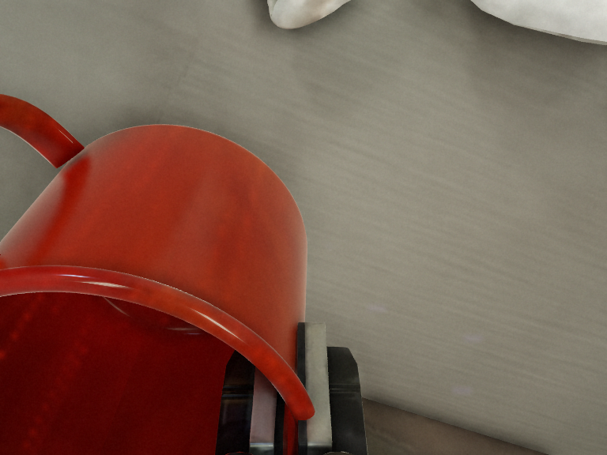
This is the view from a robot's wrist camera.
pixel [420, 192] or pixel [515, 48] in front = Pixel [515, 48]
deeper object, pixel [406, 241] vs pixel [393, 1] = Pixel [406, 241]
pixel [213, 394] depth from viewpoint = 18.5 centimetres
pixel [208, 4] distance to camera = 19.0 centimetres
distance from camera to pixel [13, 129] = 15.6 centimetres
